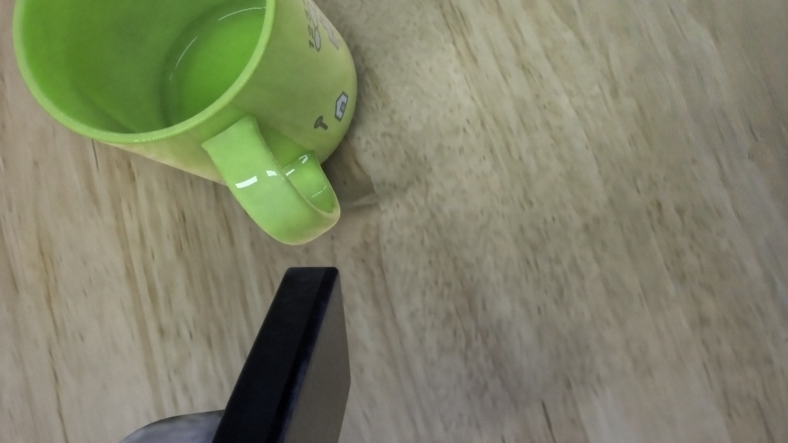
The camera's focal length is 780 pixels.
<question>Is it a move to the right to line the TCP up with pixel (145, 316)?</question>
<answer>No</answer>
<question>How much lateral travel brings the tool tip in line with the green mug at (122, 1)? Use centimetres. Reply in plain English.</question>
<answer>Measured sideways from the fingers, the position of the green mug at (122, 1) is 15.2 cm to the left.</answer>
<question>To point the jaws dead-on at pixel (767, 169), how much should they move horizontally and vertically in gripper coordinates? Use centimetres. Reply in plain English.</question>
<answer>The in-plane displacement from the gripper axis to pixel (767, 169) amounts to 9.4 cm to the right and 6.7 cm down.</answer>
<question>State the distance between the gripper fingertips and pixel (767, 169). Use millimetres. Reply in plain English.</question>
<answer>The gap from the gripper tips to pixel (767, 169) is around 211 mm.</answer>
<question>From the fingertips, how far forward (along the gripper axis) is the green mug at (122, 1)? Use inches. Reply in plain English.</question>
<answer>Projected onto the approach axis, the distance from the fingertips to the green mug at (122, 1) comes to 7.3 in.</answer>
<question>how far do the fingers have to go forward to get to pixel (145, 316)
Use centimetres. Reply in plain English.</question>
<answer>Depth-wise, along the approach, pixel (145, 316) lies in front of the fingers by 16.1 cm.</answer>
